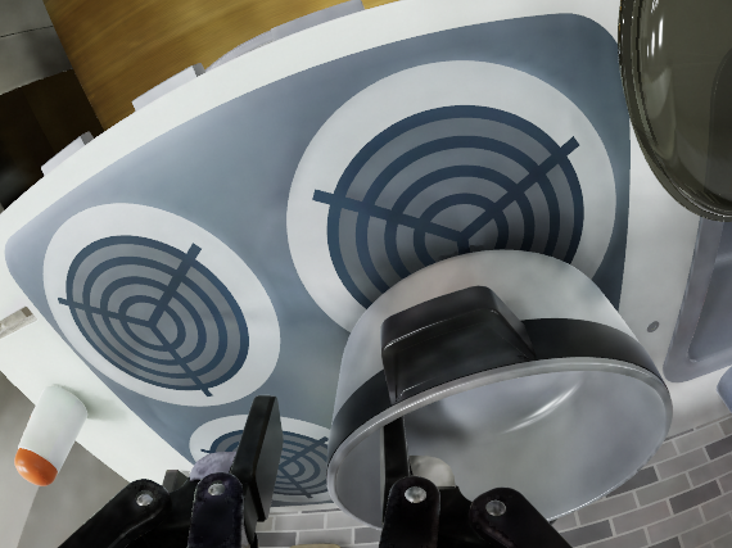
Operator: Please report the left/right offset of the white shaker from the gripper. In centimeters, please.
Robot: left: 16.5 cm
Operator: Should the TCP slide left or right to align with the point at (95,362)?
Robot: left
Operator: I'm the arm. In my wrist camera, how far is the white shaker above or below where I'm pointing, in centimeters?
Robot: down: 4.4 cm
Operator: Where is the point at (563,205) left-right relative to the gripper fingers, and how far, in centimeters?
Robot: right: 7.9 cm
